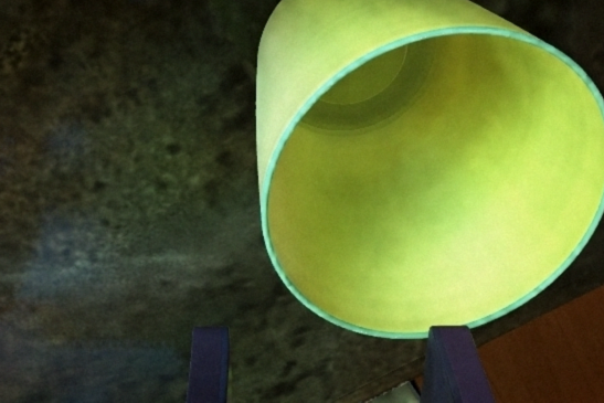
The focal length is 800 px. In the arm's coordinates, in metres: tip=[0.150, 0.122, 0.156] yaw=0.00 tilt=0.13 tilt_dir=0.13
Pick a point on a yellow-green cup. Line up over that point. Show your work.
Yellow-green cup: at (431, 149)
Spot straight below the gripper: (278, 184)
Error right in the picture ≈ 0.049 m
Error up in the picture ≈ -0.004 m
Picture right, in the arm's axes = (cos(yaw), sin(yaw)) = (cos(0.00), sin(0.00)) = (1.000, 0.000)
Picture up, in the arm's axes = (-sin(yaw), cos(yaw)) = (0.000, 1.000)
Move = error right × picture right + error up × picture up = 0.049 × (1.000, 0.000) + (-0.004) × (0.000, 1.000) = (0.049, -0.004) m
Target = tip + move = (0.150, 0.122) + (0.049, -0.004) = (0.199, 0.118) m
Distance to move = √(0.049² + (-0.004)²) = 0.049 m
Lined up before the move (within 0.02 m)? 0.049 ≥ 0.02, so no
